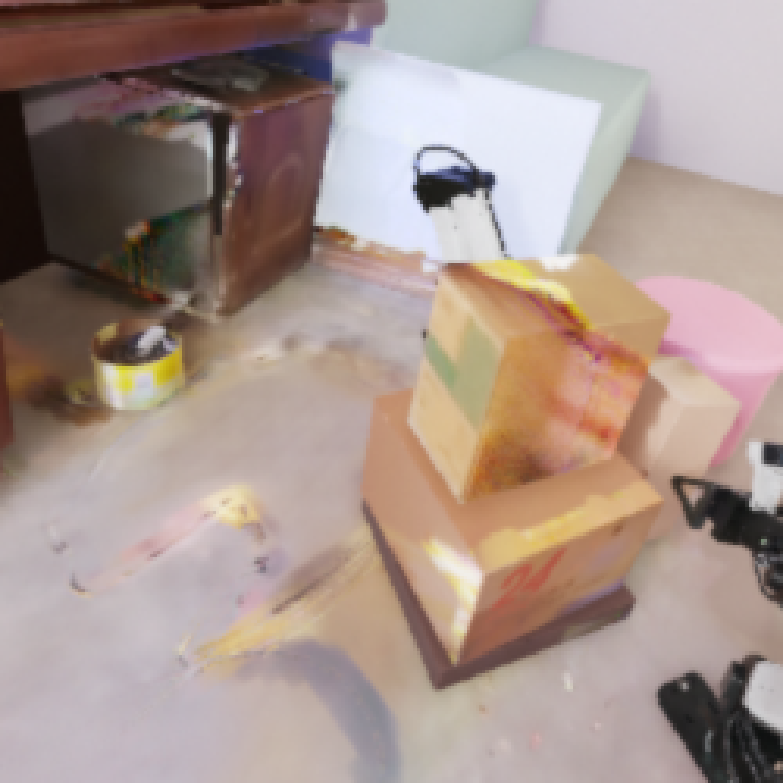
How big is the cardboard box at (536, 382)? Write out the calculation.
Actual span: about 27.7 cm
Endpoints: (514, 488), (563, 256)
Span in the image = sqrt((563 - 514)^2 + (488 - 256)^2) = 237 px
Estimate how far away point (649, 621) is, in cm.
91.9
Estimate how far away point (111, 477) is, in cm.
97.8
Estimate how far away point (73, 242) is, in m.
1.38
